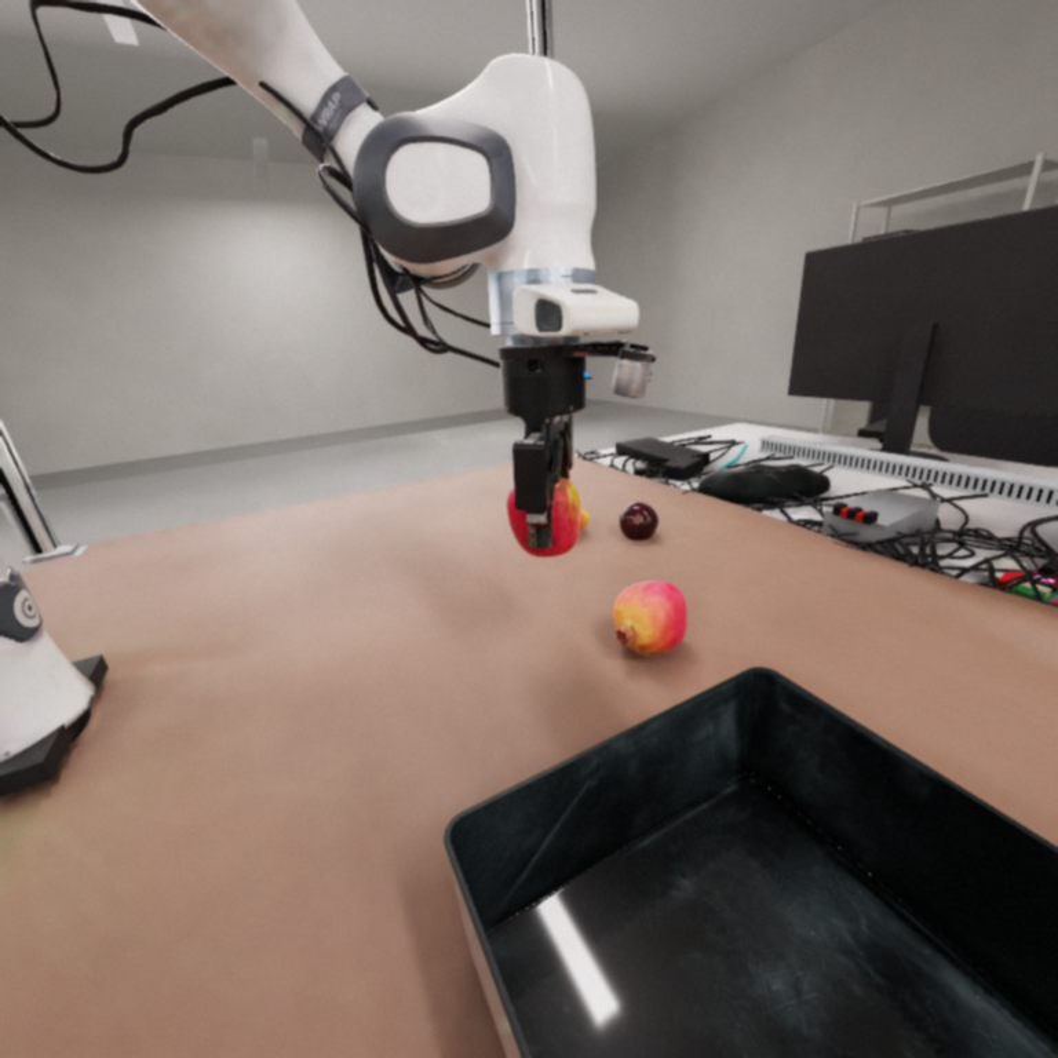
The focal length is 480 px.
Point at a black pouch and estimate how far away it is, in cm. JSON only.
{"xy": [743, 478], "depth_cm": 94.3}
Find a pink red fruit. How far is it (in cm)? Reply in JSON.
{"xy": [656, 628], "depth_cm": 47.9}
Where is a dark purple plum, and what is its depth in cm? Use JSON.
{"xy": [642, 528], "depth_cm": 77.5}
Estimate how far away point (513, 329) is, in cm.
37.9
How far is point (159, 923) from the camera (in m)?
0.30
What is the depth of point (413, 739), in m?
0.43
